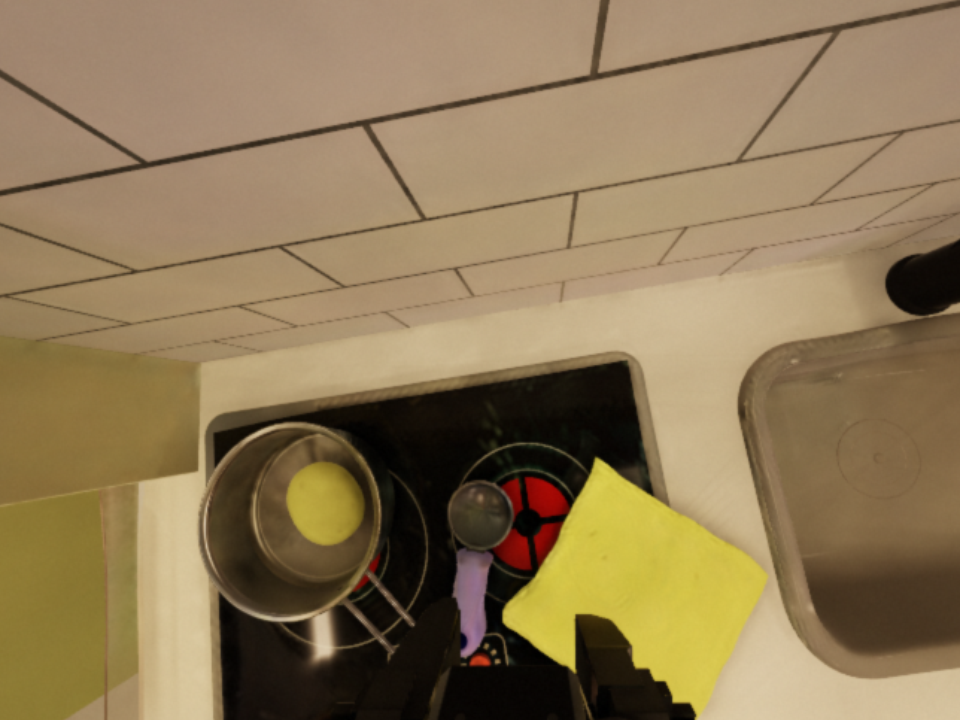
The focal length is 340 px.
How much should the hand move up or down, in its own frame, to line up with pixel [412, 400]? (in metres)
up 0.082 m
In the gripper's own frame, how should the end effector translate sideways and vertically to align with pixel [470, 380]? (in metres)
left 0.030 m, up 0.094 m
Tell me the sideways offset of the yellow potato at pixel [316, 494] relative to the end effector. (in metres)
left 0.102 m
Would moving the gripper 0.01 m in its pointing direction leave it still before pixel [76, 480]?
yes
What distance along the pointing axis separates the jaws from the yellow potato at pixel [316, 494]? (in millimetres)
38 mm
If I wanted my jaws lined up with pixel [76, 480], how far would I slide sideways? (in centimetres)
left 21.1 cm
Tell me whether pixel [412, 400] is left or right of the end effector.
left
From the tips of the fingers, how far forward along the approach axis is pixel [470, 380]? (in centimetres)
7.4 cm
